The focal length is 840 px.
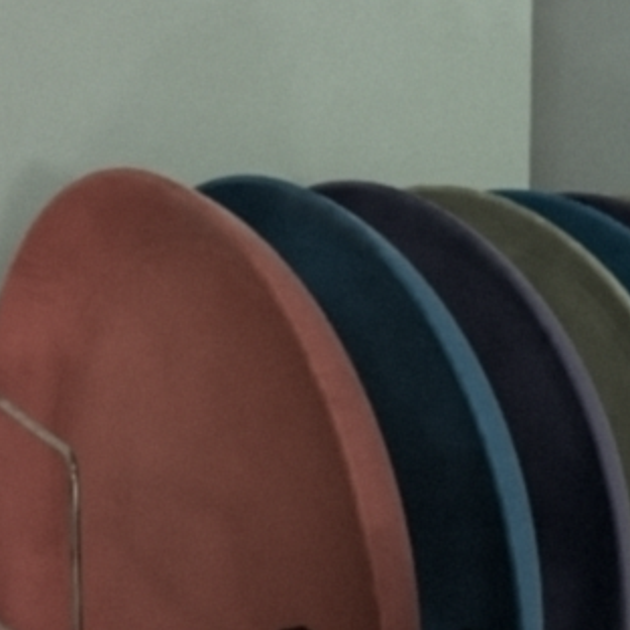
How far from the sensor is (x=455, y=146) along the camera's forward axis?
0.42m

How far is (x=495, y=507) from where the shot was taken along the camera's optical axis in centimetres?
19.3

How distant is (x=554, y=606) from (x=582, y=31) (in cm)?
34.8

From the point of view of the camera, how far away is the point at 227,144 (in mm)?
348

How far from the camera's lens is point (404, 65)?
0.40m

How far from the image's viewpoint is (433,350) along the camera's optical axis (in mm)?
206

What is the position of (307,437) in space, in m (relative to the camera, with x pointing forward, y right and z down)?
(0.191, -0.001, 0.027)

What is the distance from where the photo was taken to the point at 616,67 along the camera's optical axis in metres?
0.44

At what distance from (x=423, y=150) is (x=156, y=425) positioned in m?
0.22

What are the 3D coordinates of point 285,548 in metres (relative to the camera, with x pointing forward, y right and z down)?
(0.200, -0.006, 0.054)

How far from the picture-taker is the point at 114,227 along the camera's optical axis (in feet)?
0.80

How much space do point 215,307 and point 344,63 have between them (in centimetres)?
20.3

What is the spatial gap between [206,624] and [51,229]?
119 mm

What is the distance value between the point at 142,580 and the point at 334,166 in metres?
0.20

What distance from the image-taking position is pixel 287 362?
195mm

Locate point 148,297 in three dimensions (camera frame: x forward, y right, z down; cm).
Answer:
(24.4, -4.7, -0.5)

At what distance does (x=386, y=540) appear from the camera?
148mm
